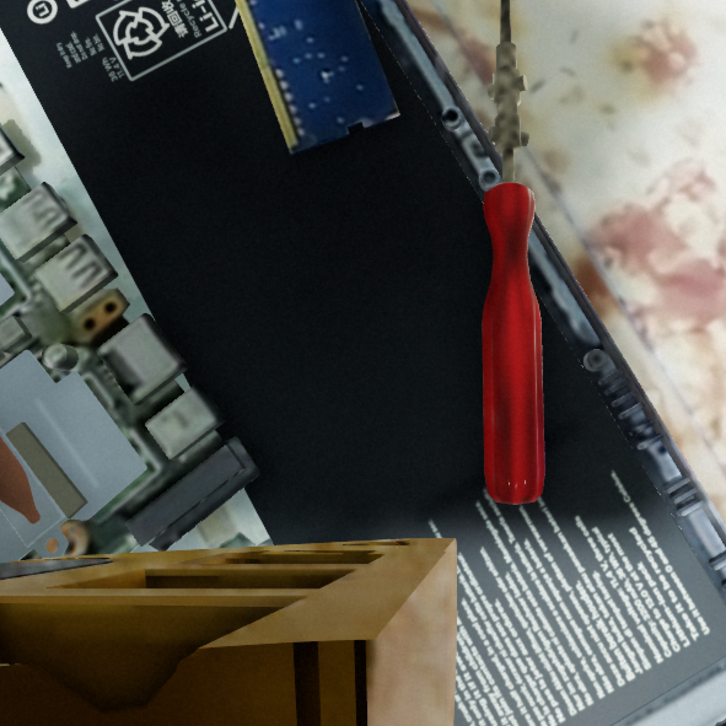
Q: Does the ray from the fingers go within 0.01 metres of the spot at (620, 424)?
(1) Yes
(2) No
A: 2
Q: How much should the claw move across and up or down to aim at the red screwdriver at (512, 353) (metres)?
A: left 0.004 metres / up 0.013 metres
Q: Estimate the left/right move needed to align the gripper with the blue ram module at (324, 48).
(1) right 0.051 metres
(2) left 0.051 metres
A: 2
Q: Gripper needs to go left or right to reach the spot at (6, 123)?
(1) left
(2) right
A: 1
Q: Which one, up or down in the camera frame, makes the tool point straight at the blue ram module at (324, 48)?
(1) up
(2) down
A: 1
Q: Would a 0.06 metres advance of the TCP along its approach vector fall short of the blue ram module at (324, 48)?
(1) No
(2) Yes
A: 2
Q: how far do I still have to push forward to be even with the red screwdriver at (512, 353)
(1) 0.056 metres
(2) 0.087 metres
(3) 0.134 metres
(4) 0.036 metres
A: 2
